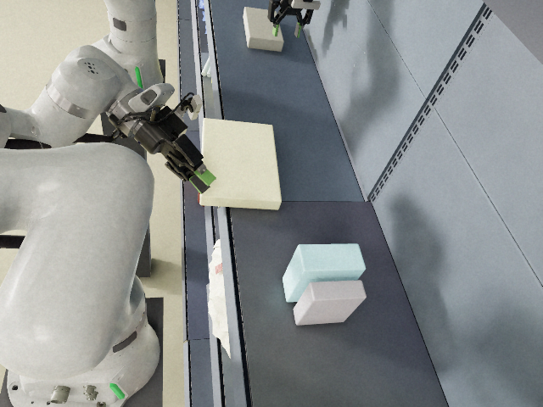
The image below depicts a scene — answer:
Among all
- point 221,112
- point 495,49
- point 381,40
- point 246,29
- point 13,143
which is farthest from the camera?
point 246,29

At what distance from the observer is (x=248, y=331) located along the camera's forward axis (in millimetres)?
761

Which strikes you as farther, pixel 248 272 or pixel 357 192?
pixel 357 192

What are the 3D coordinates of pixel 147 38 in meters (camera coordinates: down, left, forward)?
(-0.404, 0.304, 1.009)

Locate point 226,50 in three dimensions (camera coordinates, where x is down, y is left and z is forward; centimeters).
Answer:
(-49.2, 14.3, 132.6)

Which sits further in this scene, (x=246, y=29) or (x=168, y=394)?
(x=168, y=394)

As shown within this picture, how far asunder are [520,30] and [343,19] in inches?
44.61

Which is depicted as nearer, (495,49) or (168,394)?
(495,49)

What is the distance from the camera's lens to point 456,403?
0.732 metres

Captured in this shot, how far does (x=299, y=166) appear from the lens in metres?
1.061

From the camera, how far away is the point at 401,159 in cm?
90.4

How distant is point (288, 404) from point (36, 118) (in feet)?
2.153

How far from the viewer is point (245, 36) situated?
4.603 ft

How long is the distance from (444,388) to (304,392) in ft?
0.879

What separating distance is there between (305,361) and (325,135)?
63.8 centimetres

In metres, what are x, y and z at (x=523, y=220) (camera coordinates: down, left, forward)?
(0.024, -0.363, 0.597)

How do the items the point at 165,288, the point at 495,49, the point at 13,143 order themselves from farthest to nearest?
the point at 165,288 → the point at 13,143 → the point at 495,49

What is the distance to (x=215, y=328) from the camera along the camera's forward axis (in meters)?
1.092

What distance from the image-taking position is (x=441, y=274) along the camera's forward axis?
0.772 m

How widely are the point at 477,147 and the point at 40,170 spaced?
2.086 feet

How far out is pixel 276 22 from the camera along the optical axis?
1.266 metres

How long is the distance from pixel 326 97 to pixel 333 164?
288mm

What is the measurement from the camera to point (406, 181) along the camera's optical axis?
885mm
